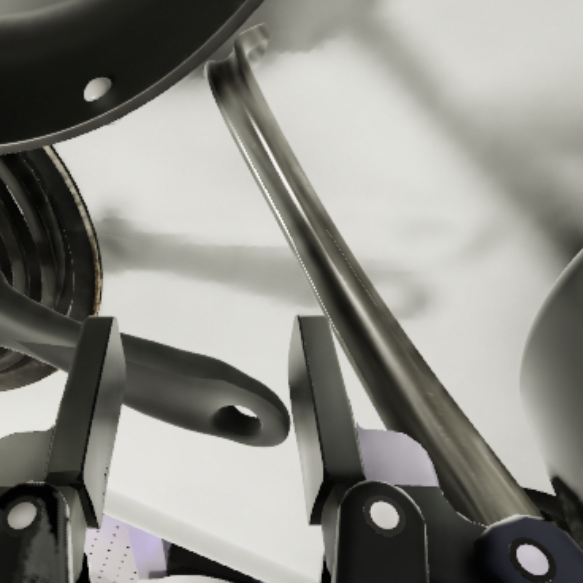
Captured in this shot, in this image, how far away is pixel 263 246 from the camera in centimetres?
24.1

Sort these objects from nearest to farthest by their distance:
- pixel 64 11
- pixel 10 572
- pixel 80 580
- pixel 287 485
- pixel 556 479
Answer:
1. pixel 10 572
2. pixel 80 580
3. pixel 64 11
4. pixel 556 479
5. pixel 287 485

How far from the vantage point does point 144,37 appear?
15.5cm

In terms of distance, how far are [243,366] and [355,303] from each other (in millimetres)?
148

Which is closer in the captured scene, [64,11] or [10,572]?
[10,572]

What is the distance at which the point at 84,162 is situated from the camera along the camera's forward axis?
21.4 cm

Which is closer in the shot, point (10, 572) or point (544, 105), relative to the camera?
point (10, 572)

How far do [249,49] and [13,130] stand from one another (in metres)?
0.077

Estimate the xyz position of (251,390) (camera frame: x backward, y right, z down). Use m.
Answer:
(-0.183, -0.016, 0.036)

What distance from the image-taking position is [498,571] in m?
0.073

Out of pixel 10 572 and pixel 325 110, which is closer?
pixel 10 572

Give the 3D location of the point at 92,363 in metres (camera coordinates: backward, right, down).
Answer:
(-0.092, -0.038, 0.014)

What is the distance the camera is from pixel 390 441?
9.2 centimetres

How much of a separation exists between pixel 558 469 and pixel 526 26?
0.161 meters

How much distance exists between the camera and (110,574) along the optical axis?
2.618 feet

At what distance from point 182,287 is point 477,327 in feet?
0.486

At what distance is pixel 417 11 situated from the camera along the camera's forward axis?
0.183m

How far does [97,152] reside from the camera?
21.2 cm

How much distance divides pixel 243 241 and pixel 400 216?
70 millimetres

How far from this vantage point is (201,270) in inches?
9.82

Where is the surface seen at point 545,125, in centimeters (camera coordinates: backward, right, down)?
(-20.9, 9.3, -6.2)

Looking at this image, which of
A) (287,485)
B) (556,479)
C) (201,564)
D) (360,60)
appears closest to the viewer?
(360,60)

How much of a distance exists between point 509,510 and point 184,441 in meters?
0.217
